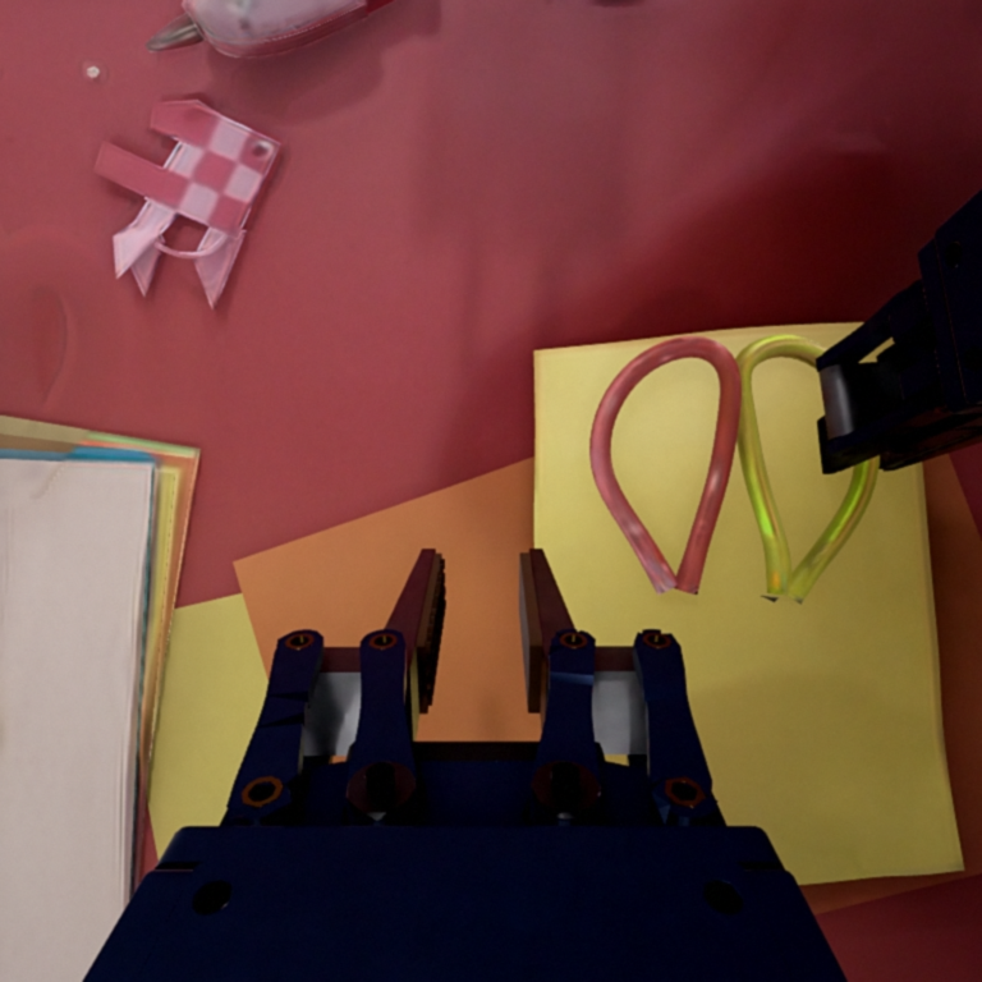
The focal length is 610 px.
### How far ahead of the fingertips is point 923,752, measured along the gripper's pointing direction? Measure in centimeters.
1.2 cm

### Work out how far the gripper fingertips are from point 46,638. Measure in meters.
0.215 m

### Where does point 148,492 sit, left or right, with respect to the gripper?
left

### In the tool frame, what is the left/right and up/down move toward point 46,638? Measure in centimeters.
left by 19.7 cm, down by 6.0 cm

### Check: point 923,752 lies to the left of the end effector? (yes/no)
no

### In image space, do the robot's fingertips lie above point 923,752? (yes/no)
yes

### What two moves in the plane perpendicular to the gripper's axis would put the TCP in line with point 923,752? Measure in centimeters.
right by 16.6 cm, down by 7.7 cm

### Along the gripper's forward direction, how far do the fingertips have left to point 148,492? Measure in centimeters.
8.2 cm

